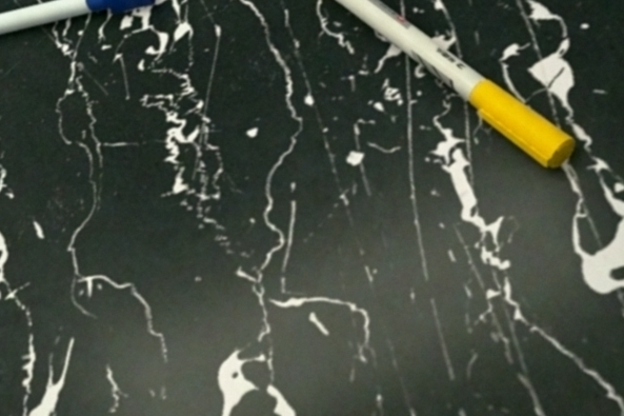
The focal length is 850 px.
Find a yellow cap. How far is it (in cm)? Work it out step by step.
Location: (559, 147)
Endpoints: (471, 91), (567, 158)
Span in the image = √((567 - 471)² + (158 - 91)²) = 117 px
True span ≈ 4.1 cm
Depth = focal length · true span / span in the image = 850 · 4.1 / 117 = 29.8 cm
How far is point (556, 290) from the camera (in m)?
0.272
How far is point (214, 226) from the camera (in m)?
0.332
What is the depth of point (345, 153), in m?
0.327
